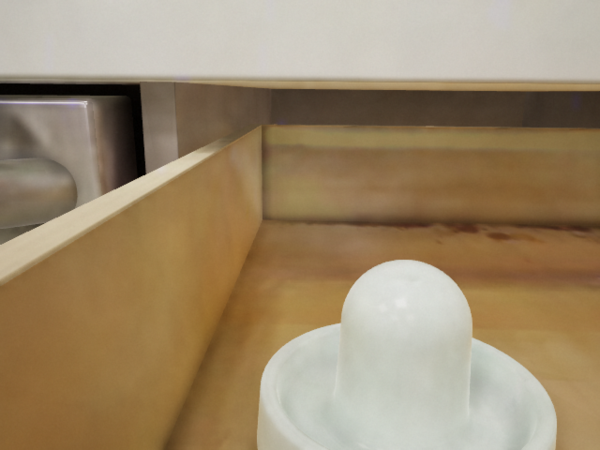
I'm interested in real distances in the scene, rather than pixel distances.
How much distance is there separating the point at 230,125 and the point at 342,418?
0.322 m

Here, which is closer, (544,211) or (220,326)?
(220,326)

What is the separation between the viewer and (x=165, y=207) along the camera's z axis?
171 millimetres

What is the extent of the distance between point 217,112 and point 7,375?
1.047ft

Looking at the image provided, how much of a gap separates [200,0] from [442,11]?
4.07 inches

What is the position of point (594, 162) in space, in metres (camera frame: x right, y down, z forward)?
(0.272, -0.057, 0.465)

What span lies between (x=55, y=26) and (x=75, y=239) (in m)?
0.156

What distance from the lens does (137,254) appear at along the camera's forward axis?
14.5cm

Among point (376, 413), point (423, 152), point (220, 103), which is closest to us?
point (376, 413)

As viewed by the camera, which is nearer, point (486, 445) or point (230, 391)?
point (486, 445)

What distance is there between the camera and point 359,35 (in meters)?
0.217

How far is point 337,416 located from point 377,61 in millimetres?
146

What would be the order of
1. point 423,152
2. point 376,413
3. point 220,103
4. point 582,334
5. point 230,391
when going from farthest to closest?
1. point 423,152
2. point 220,103
3. point 582,334
4. point 230,391
5. point 376,413

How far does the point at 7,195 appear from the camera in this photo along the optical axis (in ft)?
0.752

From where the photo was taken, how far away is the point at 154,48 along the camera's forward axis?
0.725 ft

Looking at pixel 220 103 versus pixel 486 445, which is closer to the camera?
pixel 486 445

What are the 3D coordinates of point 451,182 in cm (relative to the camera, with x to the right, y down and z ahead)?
(14.2, -4.0, 47.3)

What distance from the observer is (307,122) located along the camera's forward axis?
2.777 ft

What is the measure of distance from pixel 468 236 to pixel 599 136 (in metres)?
0.157

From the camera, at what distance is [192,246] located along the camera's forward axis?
21.0 centimetres

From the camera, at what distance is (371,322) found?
0.508ft

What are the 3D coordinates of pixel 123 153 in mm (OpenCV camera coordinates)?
(-95, -39, 273)

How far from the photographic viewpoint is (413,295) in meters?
0.153
